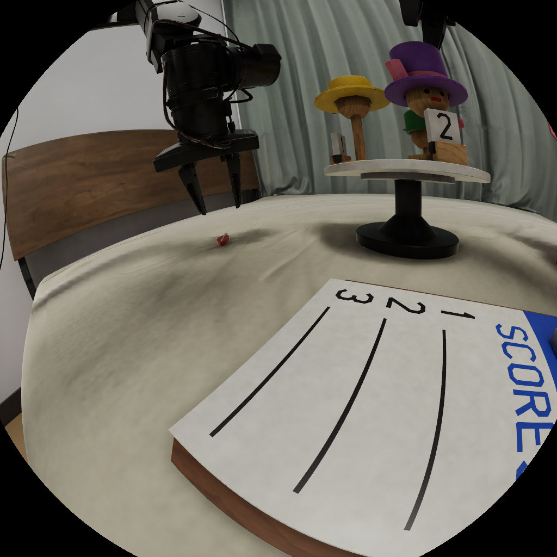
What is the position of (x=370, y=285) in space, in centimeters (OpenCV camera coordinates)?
(5.1, 0.4, 11.1)

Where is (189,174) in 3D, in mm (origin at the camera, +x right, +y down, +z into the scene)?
(-102, -120, 213)

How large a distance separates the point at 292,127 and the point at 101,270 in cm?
138.8

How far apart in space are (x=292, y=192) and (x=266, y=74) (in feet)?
4.298

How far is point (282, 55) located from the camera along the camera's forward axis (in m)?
0.907

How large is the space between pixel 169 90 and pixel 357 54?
55.86 inches

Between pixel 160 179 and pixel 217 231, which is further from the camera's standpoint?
pixel 160 179

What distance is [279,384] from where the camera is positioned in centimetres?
6.1

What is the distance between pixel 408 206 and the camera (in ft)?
0.591

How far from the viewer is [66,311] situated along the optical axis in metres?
0.149

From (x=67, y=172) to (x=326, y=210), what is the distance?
0.912 m

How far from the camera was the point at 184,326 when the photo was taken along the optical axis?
4.49 inches

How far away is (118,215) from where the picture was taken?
26.07 inches

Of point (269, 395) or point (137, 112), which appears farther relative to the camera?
point (137, 112)

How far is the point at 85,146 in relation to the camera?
1.546ft

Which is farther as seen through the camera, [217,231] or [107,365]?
[217,231]

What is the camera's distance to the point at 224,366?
0.083 meters
